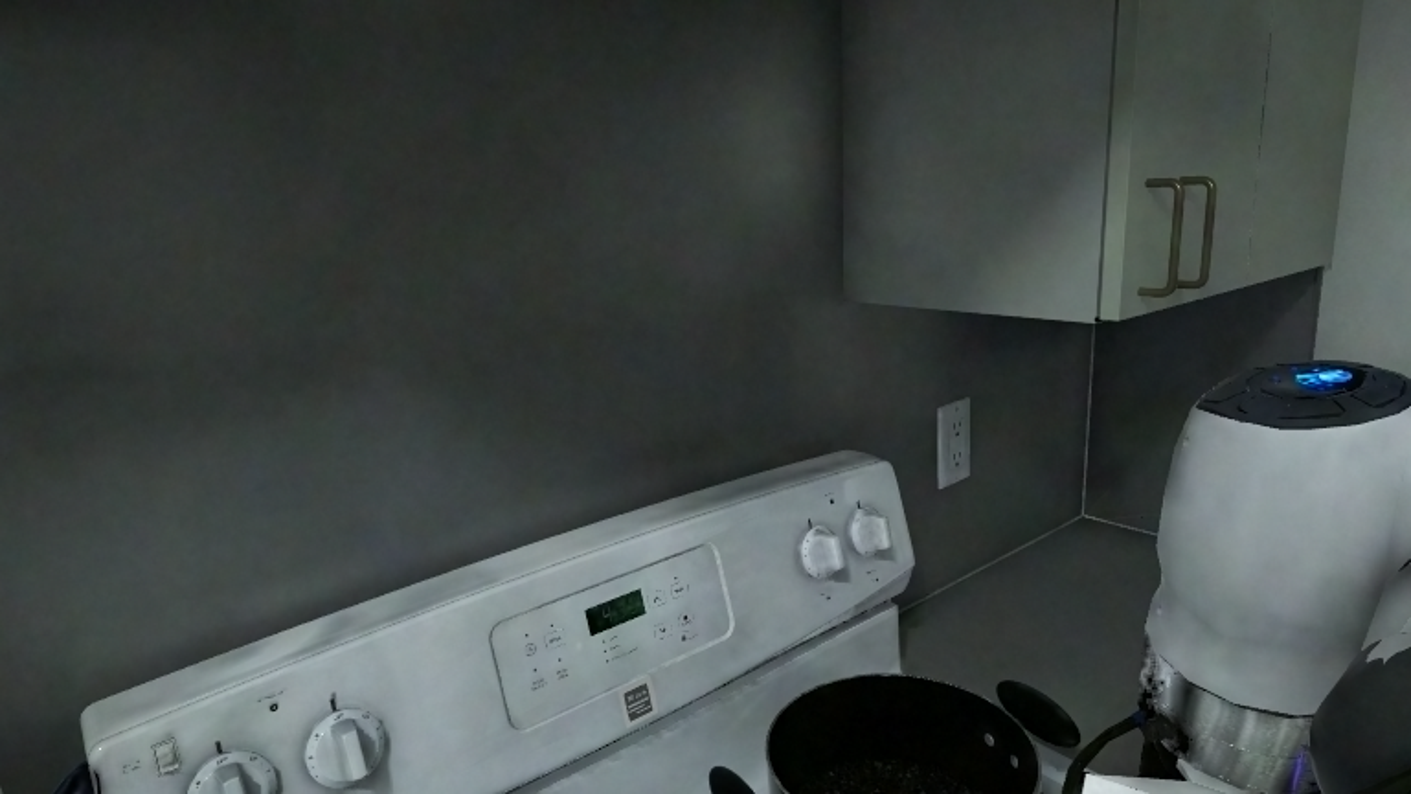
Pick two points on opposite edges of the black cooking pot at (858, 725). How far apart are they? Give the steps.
Actual span ≈ 26.6 cm
Edge pixels: (767, 733), (1079, 733)
Apparent span = 1079 - 767 = 312 px
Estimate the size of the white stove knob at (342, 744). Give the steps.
Actual span ≈ 5.4 cm
Edge pixels: (318, 720), (371, 773)
Apparent span = sqrt((371 - 318)^2 + (773 - 720)^2) = 75 px
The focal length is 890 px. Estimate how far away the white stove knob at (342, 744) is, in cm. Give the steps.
Distance from the camera = focal length * actual span / apparent span = 890 * 5.4 / 75 = 64.1 cm
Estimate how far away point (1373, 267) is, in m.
1.134
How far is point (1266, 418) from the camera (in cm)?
33.2
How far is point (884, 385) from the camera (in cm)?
109.6
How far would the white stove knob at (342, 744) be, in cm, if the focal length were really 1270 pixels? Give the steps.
Distance from the camera = focal length * actual span / apparent span = 1270 * 5.4 / 75 = 91.4 cm
